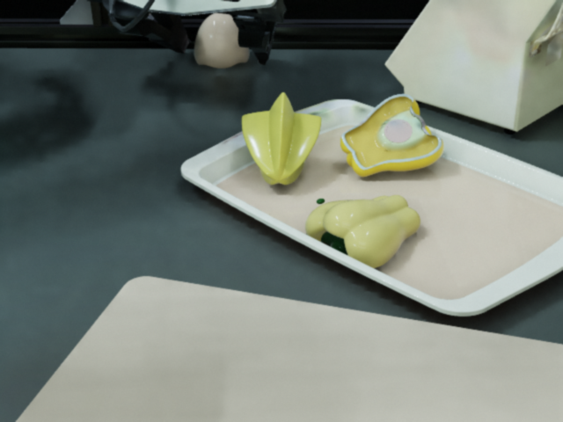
Query: Camera distance of the spot at x=34, y=363? [m]
Result: 0.429 metres
Query: Can you tell me which is farther away, the spot at x=306, y=382 or the yellow toy food at pixel x=266, y=141?
Result: The yellow toy food at pixel x=266, y=141
Query: What's the camera's distance to the spot at x=531, y=327? [m]
Result: 0.444 metres
